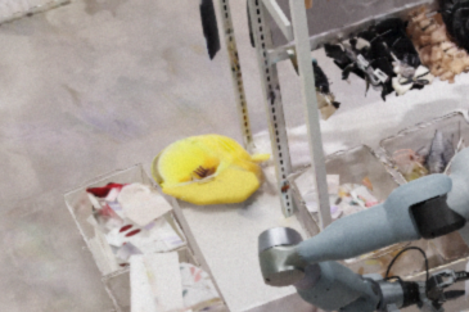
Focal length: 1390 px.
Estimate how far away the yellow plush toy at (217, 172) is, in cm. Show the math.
Actual size ≈ 30.0 cm
Edges: (159, 153), (259, 186)
Apparent size = √((259 - 159)² + (186 - 153)²) = 105 px
Distance = focal length × actual size / apparent size = 1390 × 30.0 / 105 = 397.1 cm
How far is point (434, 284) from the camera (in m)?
3.235
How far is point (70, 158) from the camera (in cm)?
413.2
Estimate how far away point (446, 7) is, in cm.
337.7
